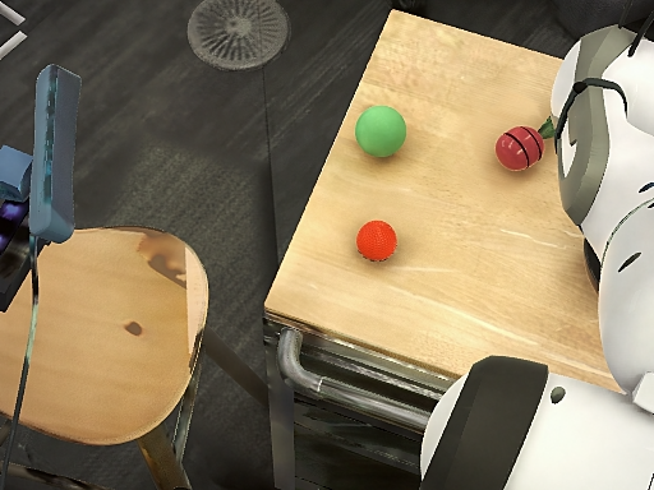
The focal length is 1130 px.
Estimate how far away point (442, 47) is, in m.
1.42
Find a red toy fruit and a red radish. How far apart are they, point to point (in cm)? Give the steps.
Red toy fruit: pixel (377, 248), depth ≈ 124.6 cm
Red radish: pixel (529, 149), depth ≈ 130.2 cm
Difference in the image plane ≈ 21.1 cm
Depth difference = 130.2 - 124.6 = 5.6 cm
Straight-line distance = √(difference in the image plane² + depth difference²) = √(21.1² + 5.6²) = 21.8 cm
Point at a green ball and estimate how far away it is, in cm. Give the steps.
Pixel: (374, 137)
Edge pixels: (355, 131), (405, 131)
Span in pixels = 405 - 355 = 50 px
True span ≈ 5.9 cm
Distance = focal length × true span / span in pixels = 1130 × 5.9 / 50 = 133.3 cm
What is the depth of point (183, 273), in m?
1.34
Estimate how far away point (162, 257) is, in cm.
135.4
